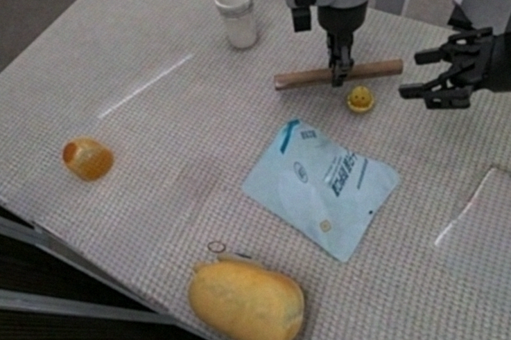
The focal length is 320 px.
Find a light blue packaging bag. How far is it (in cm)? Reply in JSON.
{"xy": [322, 188], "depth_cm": 54.4}
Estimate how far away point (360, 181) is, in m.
0.554
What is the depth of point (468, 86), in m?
0.432
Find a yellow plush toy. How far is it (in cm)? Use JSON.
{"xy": [252, 304], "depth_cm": 39.4}
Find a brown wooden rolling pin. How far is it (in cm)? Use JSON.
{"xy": [288, 79], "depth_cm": 59.8}
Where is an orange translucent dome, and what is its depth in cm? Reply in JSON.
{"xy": [77, 154], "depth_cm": 56.3}
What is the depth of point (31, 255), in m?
1.010
